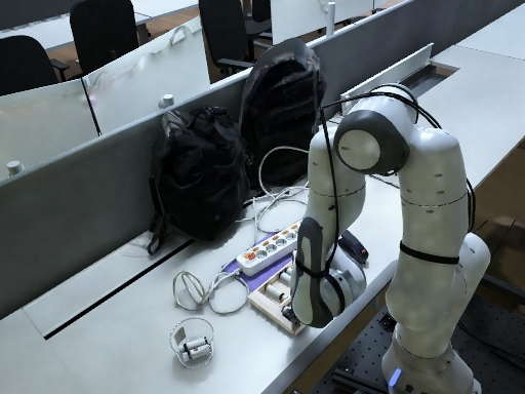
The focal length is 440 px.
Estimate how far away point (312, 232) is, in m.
0.849
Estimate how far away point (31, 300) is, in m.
1.401
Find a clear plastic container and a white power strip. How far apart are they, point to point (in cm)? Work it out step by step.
Clear plastic container: pixel (194, 326), depth ≈ 123.1 cm
White power strip: pixel (268, 253), depth ≈ 144.2 cm
Gap across the image ≈ 27.2 cm
Depth gap = 144.2 - 123.1 = 21.1 cm
Distance = √(gap across the image² + depth gap²) = √(27.2² + 21.1²) = 34.4 cm
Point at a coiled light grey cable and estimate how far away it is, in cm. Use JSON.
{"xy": [203, 298], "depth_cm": 131.0}
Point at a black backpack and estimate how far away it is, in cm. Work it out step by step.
Position in the image: (185, 144)
Edges: (198, 241), (200, 107)
Size in the image = √((200 - 198)² + (241 - 107)²) = 134 px
Physical size ≈ 44.9 cm
Distance = focal length × physical size / size in the image = 440 × 44.9 / 134 = 147.4 cm
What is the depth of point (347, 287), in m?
0.947
